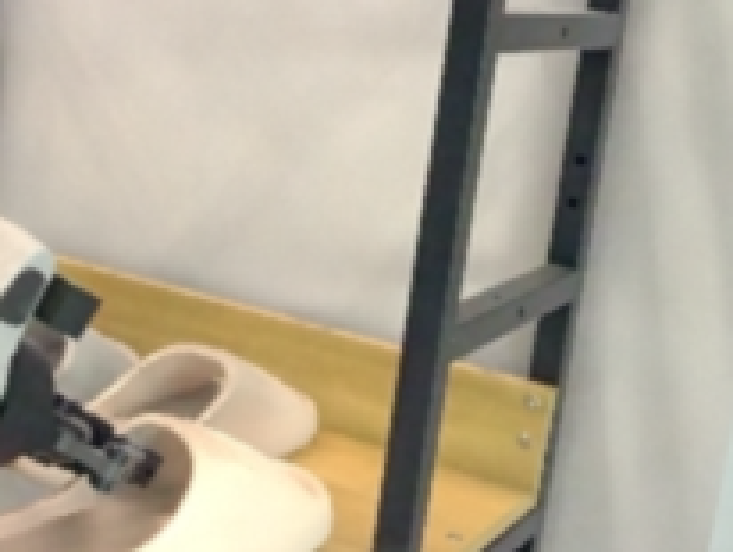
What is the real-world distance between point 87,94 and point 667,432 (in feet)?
1.862

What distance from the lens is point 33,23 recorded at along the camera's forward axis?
1393mm

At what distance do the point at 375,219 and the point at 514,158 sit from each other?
4.99 inches

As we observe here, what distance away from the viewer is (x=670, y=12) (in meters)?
1.160

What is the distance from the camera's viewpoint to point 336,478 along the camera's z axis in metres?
1.171

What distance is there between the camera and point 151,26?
134.2 cm

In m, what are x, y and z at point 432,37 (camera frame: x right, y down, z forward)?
(0.051, -0.185, 1.238)

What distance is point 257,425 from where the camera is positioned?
1.158m

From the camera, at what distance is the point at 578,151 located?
117.4 centimetres

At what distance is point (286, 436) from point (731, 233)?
352 mm

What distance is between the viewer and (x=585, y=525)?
124.8cm

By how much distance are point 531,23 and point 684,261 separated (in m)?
0.288

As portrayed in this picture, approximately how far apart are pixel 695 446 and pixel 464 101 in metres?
0.410

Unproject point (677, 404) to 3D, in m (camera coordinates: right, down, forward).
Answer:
(0.226, 0.093, 1.203)

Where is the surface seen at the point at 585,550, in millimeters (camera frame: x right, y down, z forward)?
(165, 209, 1251)

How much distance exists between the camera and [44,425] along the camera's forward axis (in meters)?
0.832

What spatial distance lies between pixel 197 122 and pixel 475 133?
470 mm

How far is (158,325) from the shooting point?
1.327 metres
